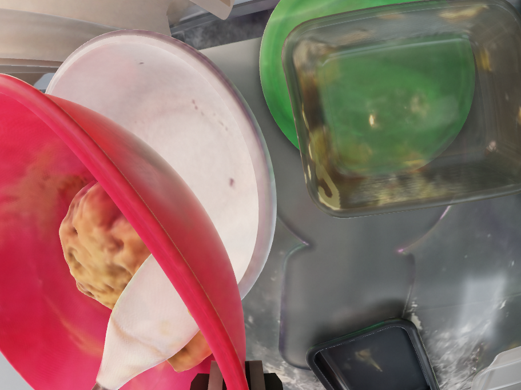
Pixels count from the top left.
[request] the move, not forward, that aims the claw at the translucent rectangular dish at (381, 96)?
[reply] 12.0 centimetres to the right, 11.4 centimetres up
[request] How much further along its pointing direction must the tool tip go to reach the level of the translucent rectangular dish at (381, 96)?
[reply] 15.4 centimetres
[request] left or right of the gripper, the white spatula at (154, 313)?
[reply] left
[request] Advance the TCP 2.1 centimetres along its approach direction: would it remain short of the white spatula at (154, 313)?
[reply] yep
